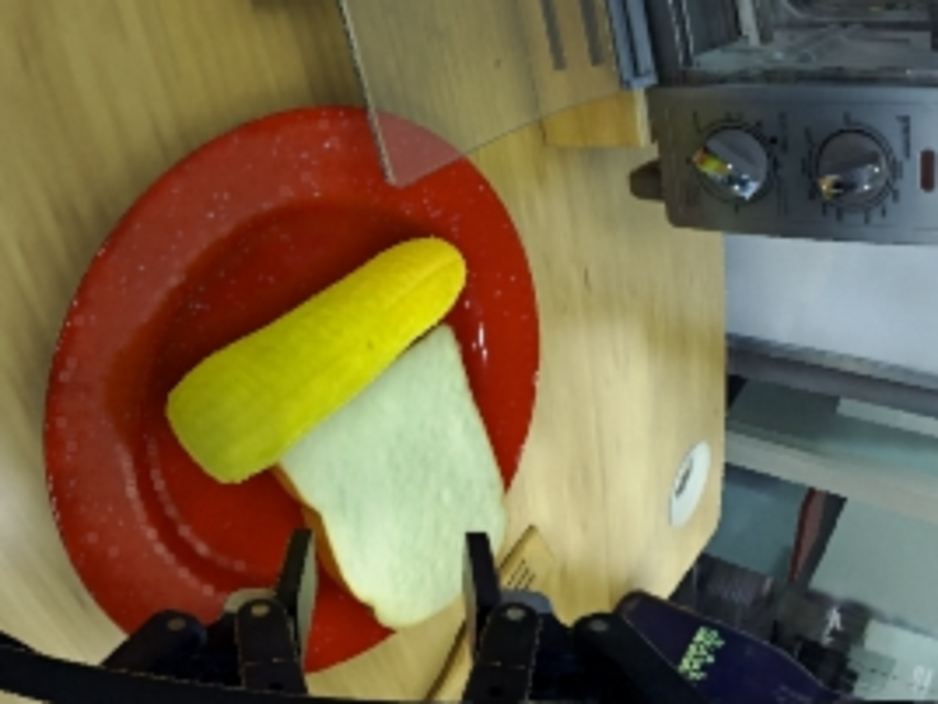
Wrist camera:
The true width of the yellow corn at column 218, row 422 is 40 millimetres.
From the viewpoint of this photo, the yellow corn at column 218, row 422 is 217 millimetres away.
